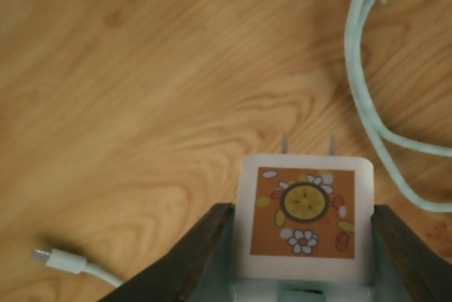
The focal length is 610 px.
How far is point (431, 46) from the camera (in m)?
0.241
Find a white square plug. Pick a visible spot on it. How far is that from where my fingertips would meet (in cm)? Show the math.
Where the fingertips would meet: at (303, 191), depth ≈ 14.5 cm
White square plug: at (317, 201), depth ≈ 13.9 cm
Forward = object depth − fingertip depth = 13.9 − 14.5 = -0.6 cm
Right of the fingertips ≈ 0.3 cm
Down from the fingertips ≈ 0.2 cm
Straight-line distance = √(forward² + right² + down²) = √((-0.6)² + 0.3² + 0.2²) = 0.7 cm
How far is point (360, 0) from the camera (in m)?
0.195
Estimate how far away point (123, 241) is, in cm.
28.6
